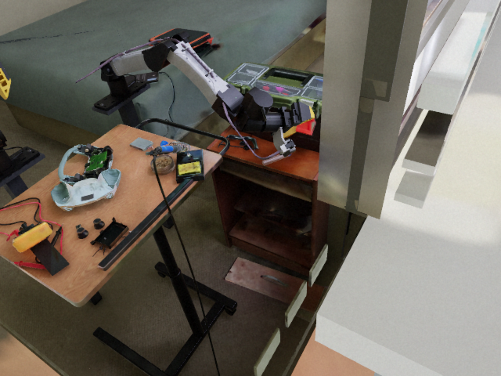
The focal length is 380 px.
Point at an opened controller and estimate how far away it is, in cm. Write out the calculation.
Pixel: (105, 160)
Edges: (57, 169), (112, 155)
Apparent size = √((112 − 57)² + (169 − 155)²) = 57 px
Actual size ≈ 14.9 cm
Depth = focal length × actual size ÷ apparent size = 380 × 14.9 ÷ 57 = 99.3 cm
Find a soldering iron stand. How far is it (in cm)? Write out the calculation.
Pixel: (184, 157)
Edges: (185, 143), (190, 178)
Apparent size = √((190 − 185)² + (178 − 143)²) = 35 px
Actual size ≈ 9.4 cm
Depth = focal length × actual size ÷ apparent size = 380 × 9.4 ÷ 35 = 102.1 cm
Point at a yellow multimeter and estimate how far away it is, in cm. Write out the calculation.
Pixel: (34, 234)
Edges: (25, 227), (56, 273)
Apparent size = √((56 − 25)² + (273 − 227)²) = 55 px
Actual size ≈ 11.9 cm
Depth = focal length × actual size ÷ apparent size = 380 × 11.9 ÷ 55 = 82.2 cm
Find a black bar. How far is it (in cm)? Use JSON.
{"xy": [105, 265], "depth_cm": 79.0}
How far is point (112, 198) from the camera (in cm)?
96.0
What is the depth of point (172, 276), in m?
1.07
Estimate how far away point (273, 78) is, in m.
1.24
